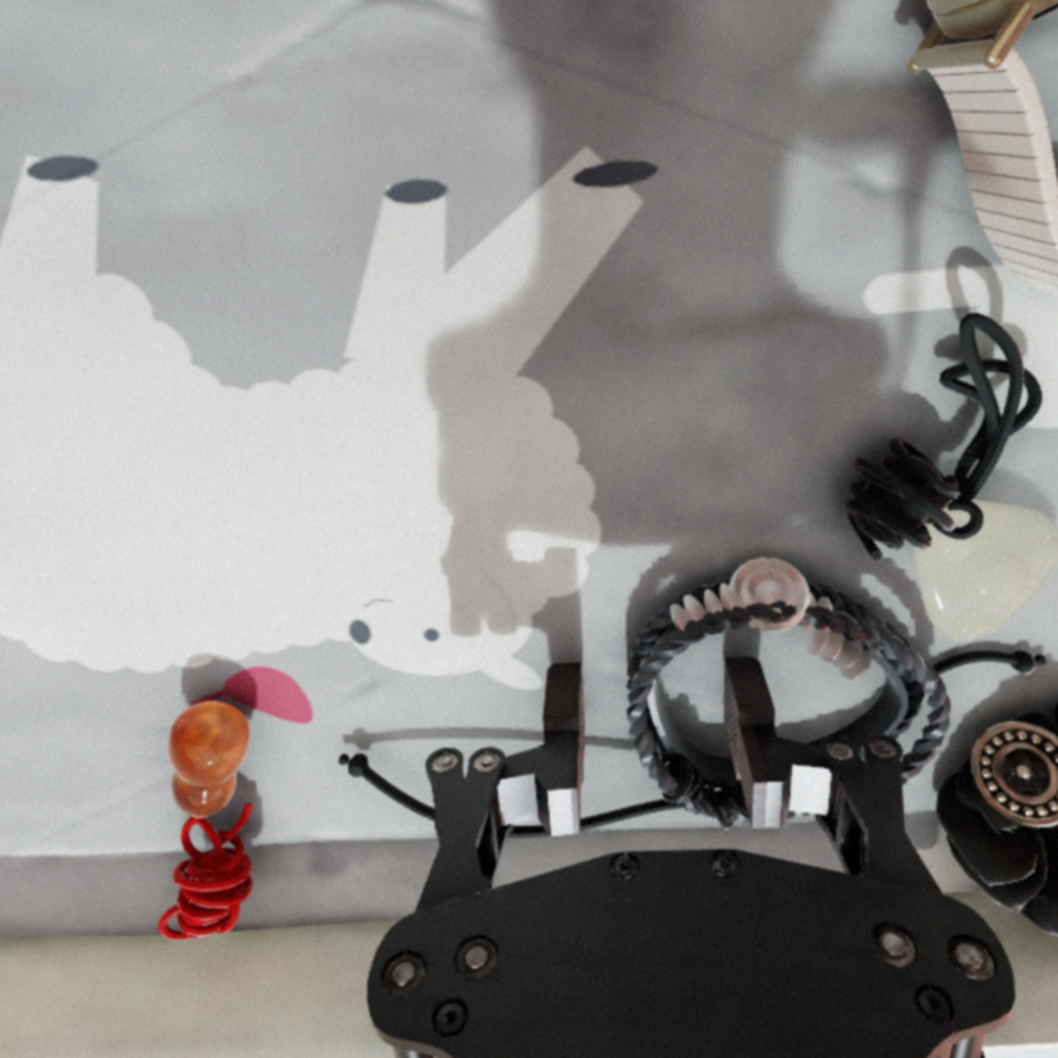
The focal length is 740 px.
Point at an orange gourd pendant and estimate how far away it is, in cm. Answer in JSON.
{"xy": [200, 767], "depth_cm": 16.7}
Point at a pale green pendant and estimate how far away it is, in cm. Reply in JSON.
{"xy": [979, 591], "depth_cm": 15.6}
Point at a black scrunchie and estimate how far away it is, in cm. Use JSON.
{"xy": [1001, 822], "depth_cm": 17.1}
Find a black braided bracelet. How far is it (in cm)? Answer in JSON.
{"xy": [758, 589], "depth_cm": 15.8}
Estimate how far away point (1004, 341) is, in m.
0.135
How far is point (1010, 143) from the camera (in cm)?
11.4
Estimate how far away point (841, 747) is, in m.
0.145
